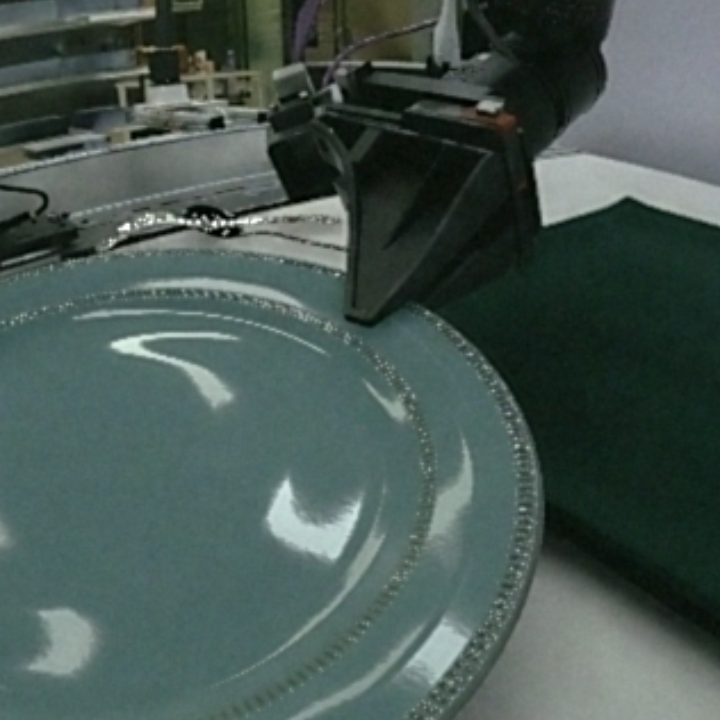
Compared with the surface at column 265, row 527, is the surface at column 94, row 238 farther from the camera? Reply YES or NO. YES.
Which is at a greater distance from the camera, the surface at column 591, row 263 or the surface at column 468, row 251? The surface at column 591, row 263.
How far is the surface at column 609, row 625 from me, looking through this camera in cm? ~16.3 cm.
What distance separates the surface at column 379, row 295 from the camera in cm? ~20.9 cm.
